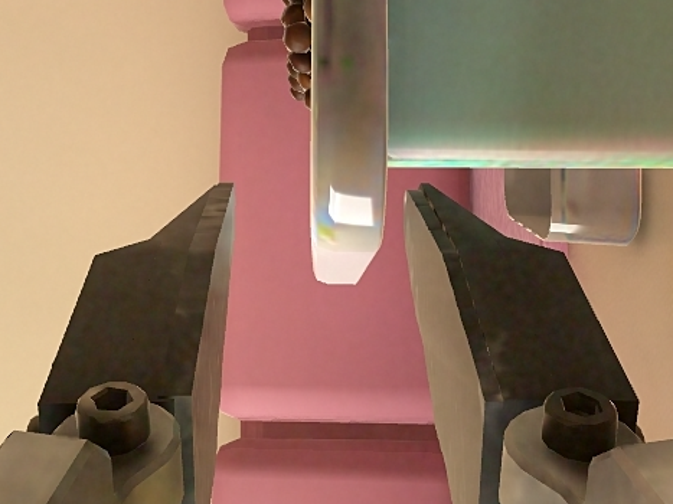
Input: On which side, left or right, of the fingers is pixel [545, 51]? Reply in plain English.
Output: Going by the photo, right.
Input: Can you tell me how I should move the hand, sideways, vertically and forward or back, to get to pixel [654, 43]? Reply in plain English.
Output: Go 7 centimetres right, 0 centimetres up and 7 centimetres forward.
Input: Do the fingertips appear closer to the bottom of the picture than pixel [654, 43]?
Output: Yes.
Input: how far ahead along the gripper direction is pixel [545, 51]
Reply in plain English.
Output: Pixel [545, 51]: 7 centimetres.
